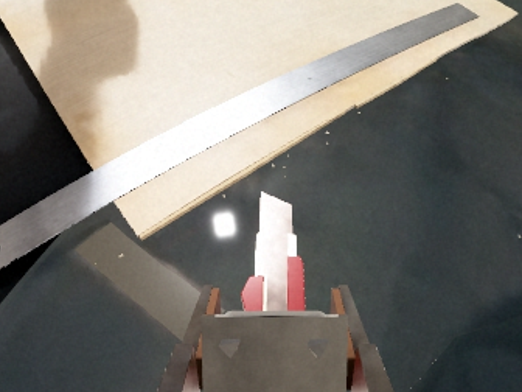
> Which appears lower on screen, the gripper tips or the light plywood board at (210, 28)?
the gripper tips
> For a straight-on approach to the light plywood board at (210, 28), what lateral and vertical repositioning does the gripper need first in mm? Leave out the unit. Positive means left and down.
[51, -117]
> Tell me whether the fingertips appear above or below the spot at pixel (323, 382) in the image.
above
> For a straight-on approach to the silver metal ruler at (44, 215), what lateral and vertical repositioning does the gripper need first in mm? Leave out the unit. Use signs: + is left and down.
[128, -19]
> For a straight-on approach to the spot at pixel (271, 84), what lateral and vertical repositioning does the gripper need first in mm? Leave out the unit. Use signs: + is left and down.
[3, -77]
